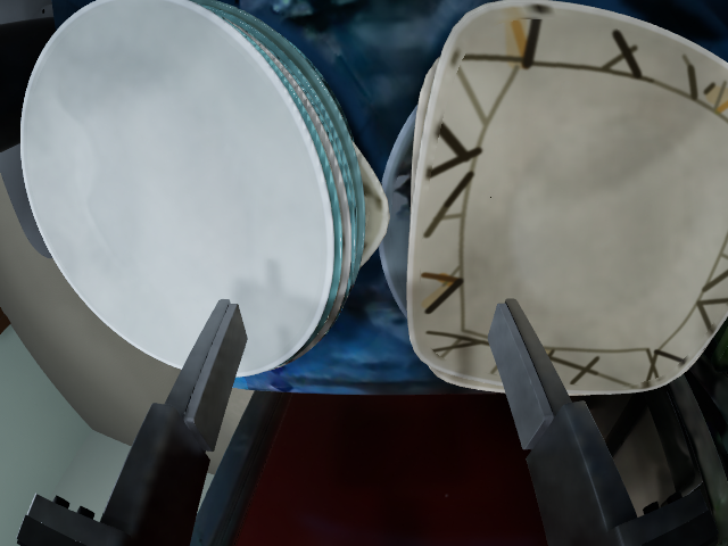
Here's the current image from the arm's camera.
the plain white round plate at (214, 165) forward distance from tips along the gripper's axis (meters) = 0.060
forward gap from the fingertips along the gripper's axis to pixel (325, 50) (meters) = 0.115
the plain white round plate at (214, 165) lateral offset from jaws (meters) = 0.070 left
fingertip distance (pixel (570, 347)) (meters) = 0.159
